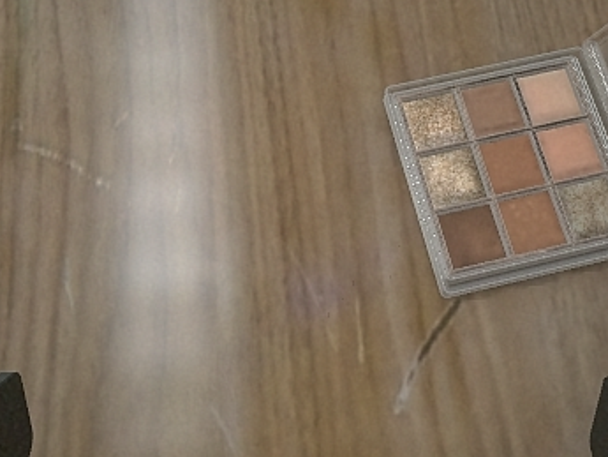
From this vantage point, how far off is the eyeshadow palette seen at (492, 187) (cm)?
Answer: 22.0 centimetres.
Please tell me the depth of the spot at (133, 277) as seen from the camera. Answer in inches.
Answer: 8.6 inches.
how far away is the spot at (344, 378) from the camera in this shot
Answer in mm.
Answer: 210 millimetres.
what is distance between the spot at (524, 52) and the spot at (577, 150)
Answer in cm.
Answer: 4.0 centimetres.
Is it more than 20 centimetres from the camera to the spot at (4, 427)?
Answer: No.
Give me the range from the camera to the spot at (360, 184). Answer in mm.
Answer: 227 millimetres.
